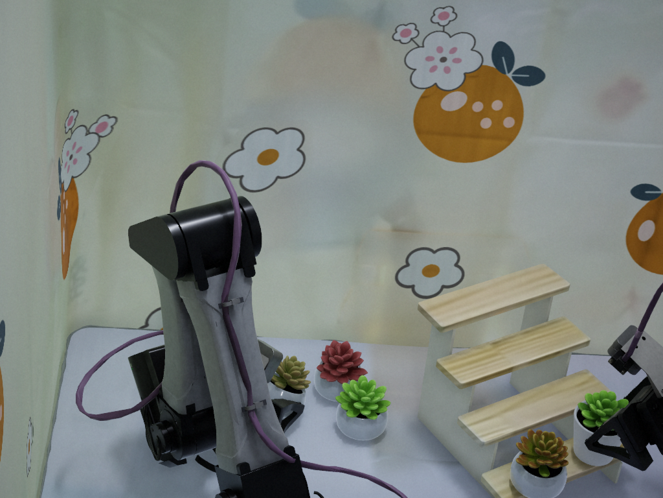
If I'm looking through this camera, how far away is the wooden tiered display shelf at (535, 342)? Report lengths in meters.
1.54m or so.

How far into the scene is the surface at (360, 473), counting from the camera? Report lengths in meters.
About 1.30m from the camera.

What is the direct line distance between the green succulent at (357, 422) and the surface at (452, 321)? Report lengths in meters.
I'd say 0.18m.

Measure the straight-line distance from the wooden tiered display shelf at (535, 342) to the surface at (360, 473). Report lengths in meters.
Best guess: 0.34m.

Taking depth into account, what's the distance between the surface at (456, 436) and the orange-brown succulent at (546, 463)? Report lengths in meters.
It's about 0.15m.

